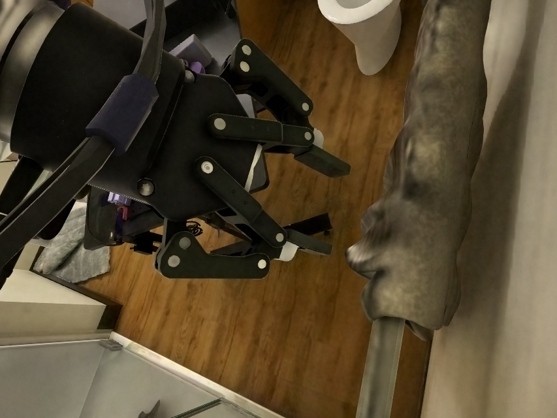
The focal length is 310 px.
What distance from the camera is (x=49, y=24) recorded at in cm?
12.0

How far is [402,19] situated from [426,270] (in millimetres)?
1827

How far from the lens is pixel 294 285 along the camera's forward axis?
1.40m

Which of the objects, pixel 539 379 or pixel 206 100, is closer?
pixel 539 379

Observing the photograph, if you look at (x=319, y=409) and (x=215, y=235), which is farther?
(x=215, y=235)

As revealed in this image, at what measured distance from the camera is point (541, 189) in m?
0.15

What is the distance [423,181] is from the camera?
0.634 feet

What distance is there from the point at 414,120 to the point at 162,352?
1.70 metres

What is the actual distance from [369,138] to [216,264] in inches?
56.27

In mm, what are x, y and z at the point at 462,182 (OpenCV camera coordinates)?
(122, -18, 205)

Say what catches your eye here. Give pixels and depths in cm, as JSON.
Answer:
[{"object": "towel", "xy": [416, 202], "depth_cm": 19.0}]

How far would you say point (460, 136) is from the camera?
204mm

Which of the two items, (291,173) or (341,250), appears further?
(291,173)

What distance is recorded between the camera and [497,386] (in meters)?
0.17

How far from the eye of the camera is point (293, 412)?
1.24 metres

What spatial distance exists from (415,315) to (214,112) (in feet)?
0.53

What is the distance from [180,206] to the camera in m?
0.16

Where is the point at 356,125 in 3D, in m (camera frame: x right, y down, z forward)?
(0.383, -0.411, 1.515)
